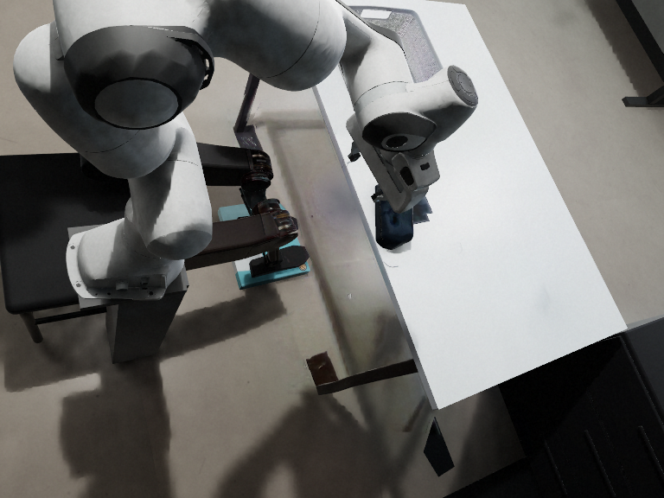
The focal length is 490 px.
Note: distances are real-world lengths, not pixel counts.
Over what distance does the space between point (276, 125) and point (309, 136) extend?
169 mm

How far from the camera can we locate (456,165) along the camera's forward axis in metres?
1.533

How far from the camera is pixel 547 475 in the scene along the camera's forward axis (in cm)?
198.9

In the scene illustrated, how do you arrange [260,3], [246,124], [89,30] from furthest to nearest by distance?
[246,124] > [260,3] > [89,30]

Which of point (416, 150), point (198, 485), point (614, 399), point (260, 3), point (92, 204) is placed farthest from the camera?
point (614, 399)

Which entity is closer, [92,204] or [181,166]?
[181,166]

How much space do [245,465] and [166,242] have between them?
4.057ft

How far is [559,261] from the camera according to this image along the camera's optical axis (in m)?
1.556

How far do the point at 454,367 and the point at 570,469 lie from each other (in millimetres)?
1050

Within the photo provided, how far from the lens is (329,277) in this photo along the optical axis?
207.4 centimetres

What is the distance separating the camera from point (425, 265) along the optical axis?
1.330 metres

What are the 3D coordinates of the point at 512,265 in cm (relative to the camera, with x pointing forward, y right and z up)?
(146.3, 54.2, -5.1)

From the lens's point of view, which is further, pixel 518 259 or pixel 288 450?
pixel 288 450

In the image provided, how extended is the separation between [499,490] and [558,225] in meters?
1.141

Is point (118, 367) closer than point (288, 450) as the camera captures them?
Yes

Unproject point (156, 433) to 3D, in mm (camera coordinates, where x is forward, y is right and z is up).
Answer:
(1589, -575, -603)

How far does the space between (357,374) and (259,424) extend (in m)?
0.434

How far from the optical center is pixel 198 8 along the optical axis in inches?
16.48

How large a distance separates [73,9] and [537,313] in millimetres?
1372

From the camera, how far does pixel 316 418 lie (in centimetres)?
182.1

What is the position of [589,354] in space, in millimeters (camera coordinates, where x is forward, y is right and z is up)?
(1752, 926, -381)

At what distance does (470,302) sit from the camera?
4.410 feet

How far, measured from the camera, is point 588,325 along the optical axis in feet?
4.907
